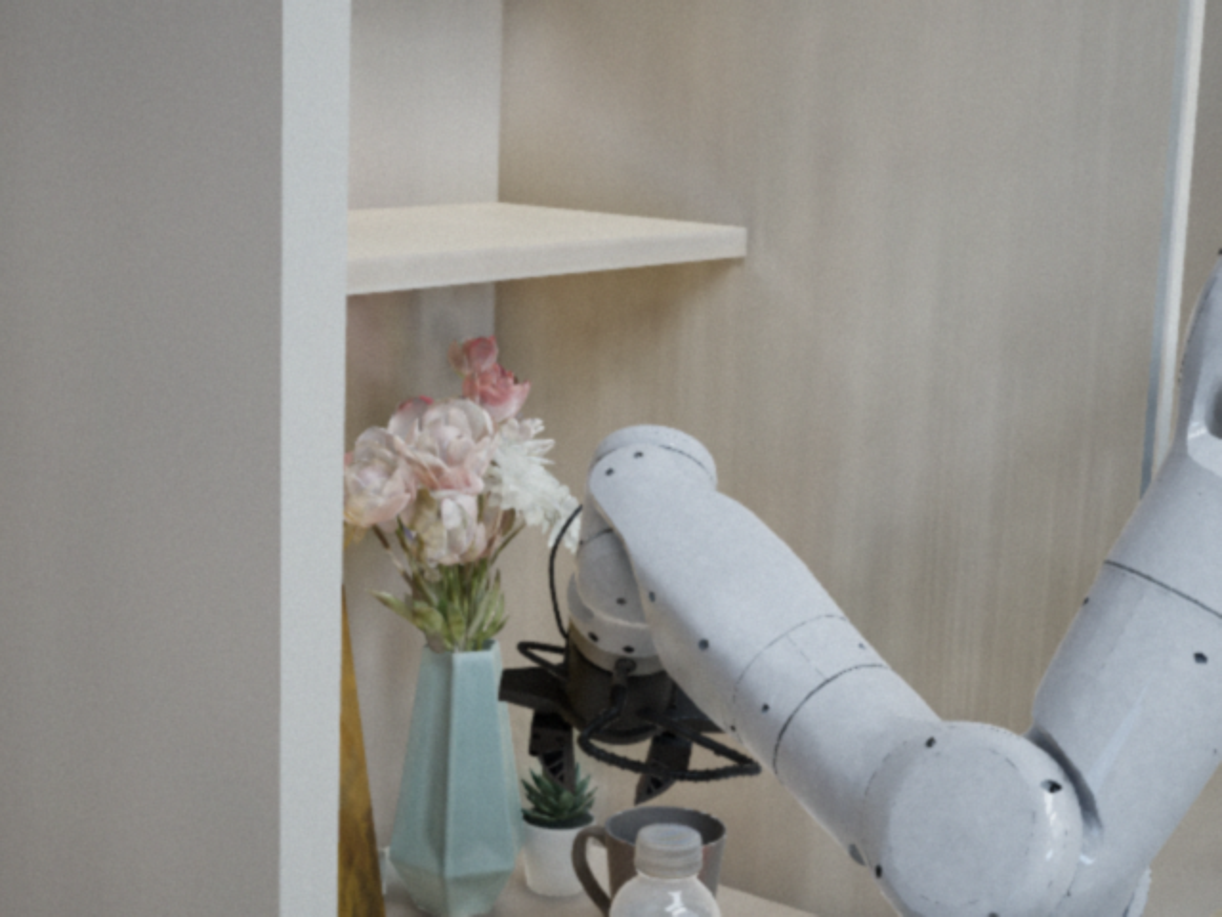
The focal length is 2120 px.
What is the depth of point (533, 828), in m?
1.64
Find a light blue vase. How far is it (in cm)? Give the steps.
Position in the image: (472, 866)
Edge pixels: (403, 766), (516, 785)
Size in the image = √((516 - 403)² + (785 - 766)²) = 115 px
Real size ≈ 9.0 cm
Distance from the camera = focal length × real size / size in the image = 2120 × 9.0 / 115 = 165.9 cm
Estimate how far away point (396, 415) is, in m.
1.49
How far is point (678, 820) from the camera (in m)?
1.55
